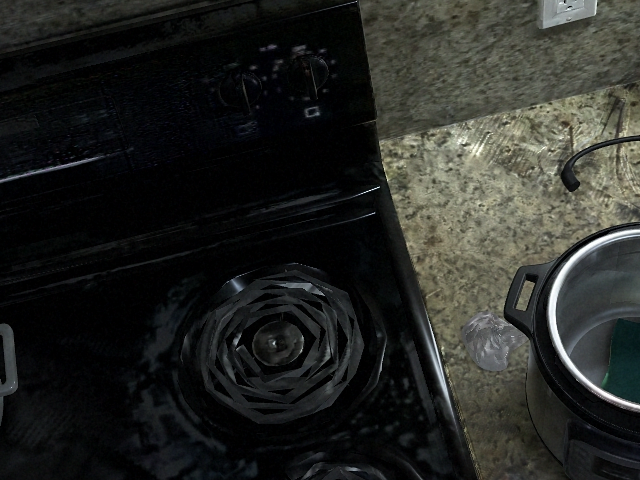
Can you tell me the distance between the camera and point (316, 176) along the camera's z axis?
4.706 feet

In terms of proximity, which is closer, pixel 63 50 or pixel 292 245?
pixel 63 50

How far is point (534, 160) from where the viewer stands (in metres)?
1.50

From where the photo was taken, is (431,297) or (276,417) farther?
(431,297)

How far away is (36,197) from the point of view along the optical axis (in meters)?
1.30

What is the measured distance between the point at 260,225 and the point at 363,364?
213mm

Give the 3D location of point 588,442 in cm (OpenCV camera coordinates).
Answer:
(24.9, 18.8, 111.5)

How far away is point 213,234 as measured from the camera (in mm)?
1414

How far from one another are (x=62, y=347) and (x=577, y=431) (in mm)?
585

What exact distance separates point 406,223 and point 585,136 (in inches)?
10.05

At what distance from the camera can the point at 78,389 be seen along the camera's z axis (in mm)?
1329

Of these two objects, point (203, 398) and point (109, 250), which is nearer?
point (203, 398)

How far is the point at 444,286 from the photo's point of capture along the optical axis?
141.1 cm

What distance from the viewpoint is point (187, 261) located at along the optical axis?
1405mm

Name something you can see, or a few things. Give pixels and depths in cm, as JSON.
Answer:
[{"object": "black power cord", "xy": [566, 175], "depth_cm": 143.1}, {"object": "crumpled grey wrap", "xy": [498, 340], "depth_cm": 134.1}, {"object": "burner knob", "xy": [247, 89], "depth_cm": 123.8}]

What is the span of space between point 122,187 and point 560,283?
51.5cm

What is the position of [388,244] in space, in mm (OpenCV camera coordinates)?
(79, 5, 1382)

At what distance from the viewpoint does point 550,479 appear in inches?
49.96
